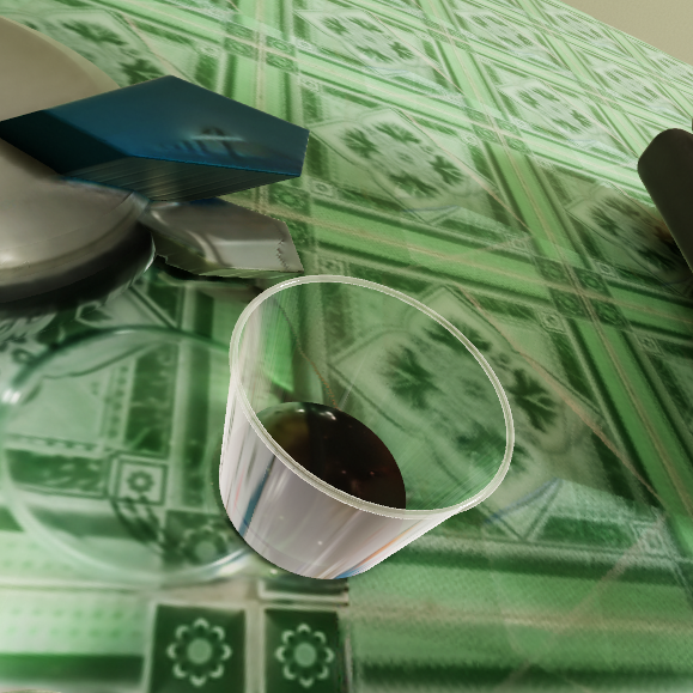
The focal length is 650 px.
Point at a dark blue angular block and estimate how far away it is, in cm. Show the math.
Pixel: (184, 151)
Edge pixels: (50, 106), (300, 175)
Apparent size = sqrt((300 - 50)^2 + (175 - 106)^2) = 259 px
Real size: about 12.9 cm
Depth = focal length * real size / apparent size = 650 * 12.9 / 259 = 32.4 cm
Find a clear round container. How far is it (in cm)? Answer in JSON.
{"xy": [354, 464], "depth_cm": 33.8}
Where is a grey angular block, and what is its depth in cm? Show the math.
Pixel: (174, 230)
Edge pixels: (152, 233), (292, 241)
Apparent size = sqrt((292 - 152)^2 + (241 - 233)^2) = 140 px
Real size: about 8.8 cm
Depth = focal length * real size / apparent size = 650 * 8.8 / 140 = 40.9 cm
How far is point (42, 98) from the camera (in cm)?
37.0
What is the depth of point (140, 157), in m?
0.32
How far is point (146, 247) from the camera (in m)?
0.38
